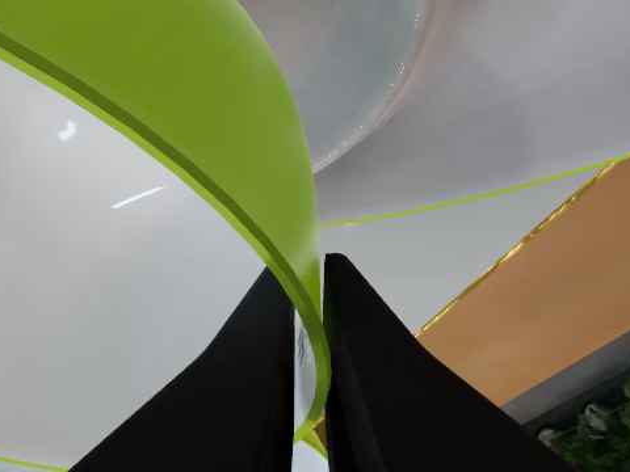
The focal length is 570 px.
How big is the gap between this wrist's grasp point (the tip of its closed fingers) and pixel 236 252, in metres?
0.042

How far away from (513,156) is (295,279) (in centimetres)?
12.5

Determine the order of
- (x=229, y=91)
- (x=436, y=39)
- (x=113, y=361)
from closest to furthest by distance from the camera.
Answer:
(x=229, y=91), (x=113, y=361), (x=436, y=39)

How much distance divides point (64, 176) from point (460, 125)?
0.370 ft

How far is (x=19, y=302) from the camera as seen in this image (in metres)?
0.135

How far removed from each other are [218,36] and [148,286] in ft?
0.281

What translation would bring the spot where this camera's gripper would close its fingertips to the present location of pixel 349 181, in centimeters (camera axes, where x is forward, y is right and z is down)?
(9.5, 1.2, -2.6)

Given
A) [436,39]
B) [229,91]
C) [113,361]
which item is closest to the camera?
[229,91]

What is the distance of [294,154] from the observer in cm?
7.7

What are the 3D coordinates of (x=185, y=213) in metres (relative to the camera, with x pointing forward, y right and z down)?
(0.137, -0.031, -0.006)

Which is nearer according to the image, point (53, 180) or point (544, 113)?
point (53, 180)

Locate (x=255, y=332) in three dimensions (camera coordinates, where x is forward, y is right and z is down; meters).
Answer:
(0.058, -0.006, 0.010)

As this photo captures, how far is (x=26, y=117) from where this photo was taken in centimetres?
12.5

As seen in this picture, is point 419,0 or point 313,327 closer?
point 313,327

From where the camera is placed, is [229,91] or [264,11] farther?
[264,11]

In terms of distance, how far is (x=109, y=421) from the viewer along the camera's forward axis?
0.124m

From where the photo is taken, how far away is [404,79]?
151 mm

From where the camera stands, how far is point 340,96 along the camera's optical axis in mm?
169

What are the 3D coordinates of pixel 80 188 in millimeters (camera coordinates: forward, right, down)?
(138, -58, -12)

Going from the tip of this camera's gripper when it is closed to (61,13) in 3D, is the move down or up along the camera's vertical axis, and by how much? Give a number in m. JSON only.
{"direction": "up", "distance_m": 0.027}

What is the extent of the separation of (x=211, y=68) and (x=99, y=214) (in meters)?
0.091

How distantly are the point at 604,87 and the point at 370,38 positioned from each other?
6.5 cm

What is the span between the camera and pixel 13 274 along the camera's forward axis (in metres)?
0.136

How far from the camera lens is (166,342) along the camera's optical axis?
0.131 m

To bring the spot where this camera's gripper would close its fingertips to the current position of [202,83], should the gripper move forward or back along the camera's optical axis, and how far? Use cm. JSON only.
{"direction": "back", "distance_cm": 3.1}

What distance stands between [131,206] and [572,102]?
12.2cm

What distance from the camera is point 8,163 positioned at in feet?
0.436
